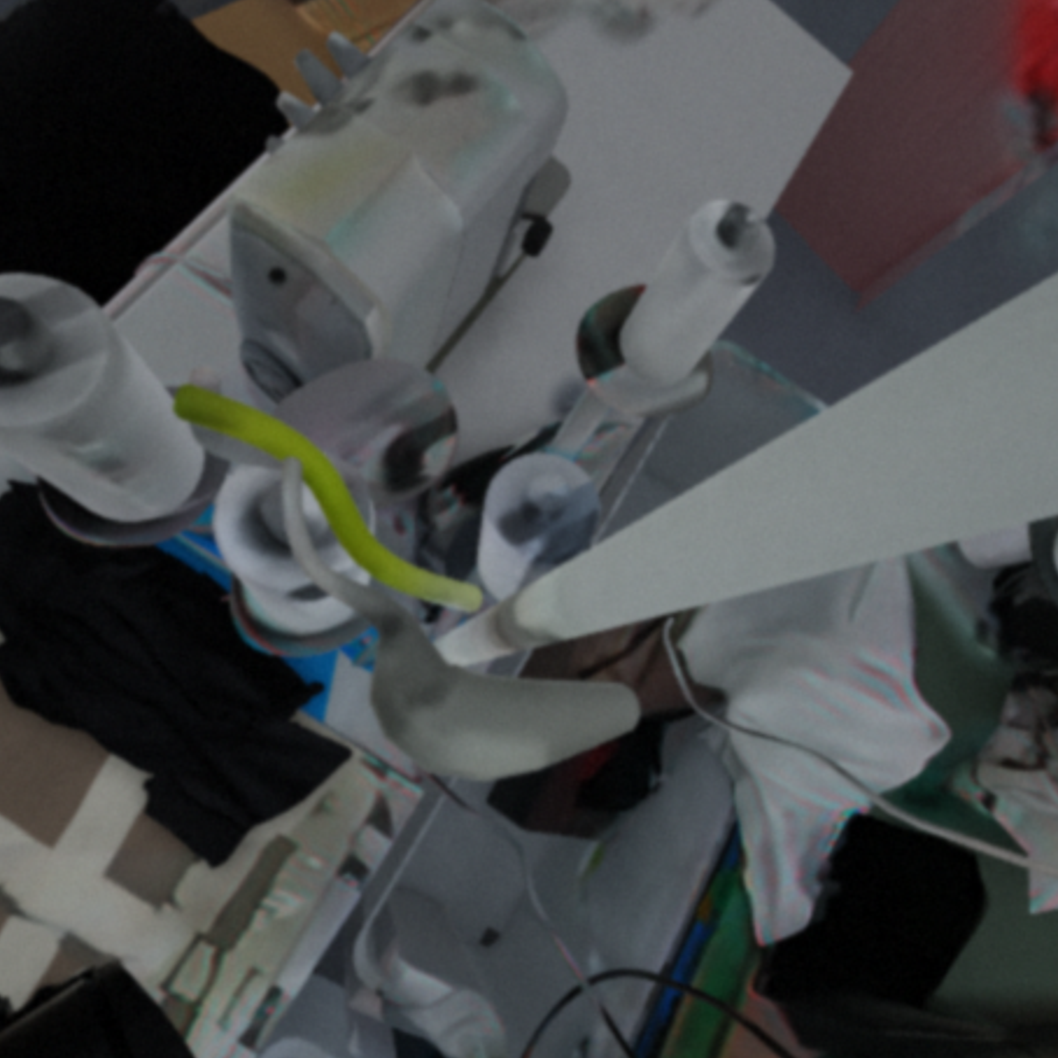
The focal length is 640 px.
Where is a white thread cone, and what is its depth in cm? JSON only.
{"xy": [52, 369], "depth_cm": 28.5}
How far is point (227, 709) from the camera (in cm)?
56.5
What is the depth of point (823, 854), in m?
0.686
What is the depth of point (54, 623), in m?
0.536
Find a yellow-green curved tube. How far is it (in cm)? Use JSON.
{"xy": [196, 401], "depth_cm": 17.5}
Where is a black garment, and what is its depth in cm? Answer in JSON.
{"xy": [199, 730], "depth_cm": 55.5}
